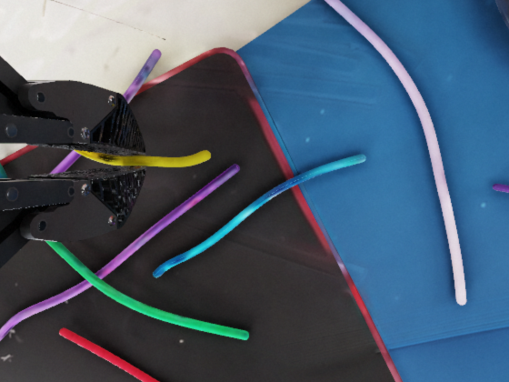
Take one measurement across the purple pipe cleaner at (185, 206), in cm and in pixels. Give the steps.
Physical size ≈ 13.4 cm
Edges: (97, 276), (238, 165)
Size in pixels = sqrt((238 - 97)^2 + (276 - 165)^2) = 179 px
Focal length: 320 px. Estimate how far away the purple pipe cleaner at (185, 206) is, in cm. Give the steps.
Depth = focal length * physical size / size in pixels = 320 * 13.4 / 179 = 24.0 cm
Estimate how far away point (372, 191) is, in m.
0.227
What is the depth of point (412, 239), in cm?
22.7
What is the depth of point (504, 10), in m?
0.179
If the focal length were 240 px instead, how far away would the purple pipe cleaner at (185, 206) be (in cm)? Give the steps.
Depth = focal length * physical size / size in pixels = 240 * 13.4 / 179 = 18.0 cm
